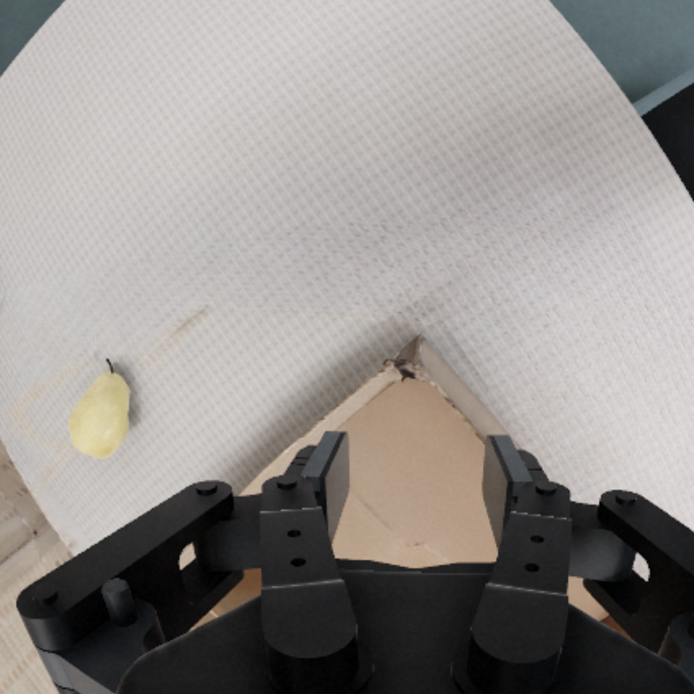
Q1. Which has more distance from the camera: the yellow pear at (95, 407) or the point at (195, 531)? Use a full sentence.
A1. Seen from the camera, of the point at (195, 531) and the yellow pear at (95, 407) the further one is the yellow pear at (95, 407).

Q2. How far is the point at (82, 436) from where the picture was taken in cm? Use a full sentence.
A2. Along the camera's viewing axis, the point at (82, 436) is 38.6 centimetres out.

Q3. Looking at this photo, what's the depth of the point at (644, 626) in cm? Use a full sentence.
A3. The point at (644, 626) is at a depth of 7.6 centimetres.

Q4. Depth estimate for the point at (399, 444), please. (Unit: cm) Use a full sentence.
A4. The point at (399, 444) sits 39.9 centimetres from the camera.

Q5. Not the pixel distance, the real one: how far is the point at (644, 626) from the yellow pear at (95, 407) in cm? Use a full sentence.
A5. distance from the point at (644, 626) to the yellow pear at (95, 407) is roughly 42.3 centimetres

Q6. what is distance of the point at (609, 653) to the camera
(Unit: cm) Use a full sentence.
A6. The z-distance from the camera to the point at (609, 653) is 5.3 centimetres.

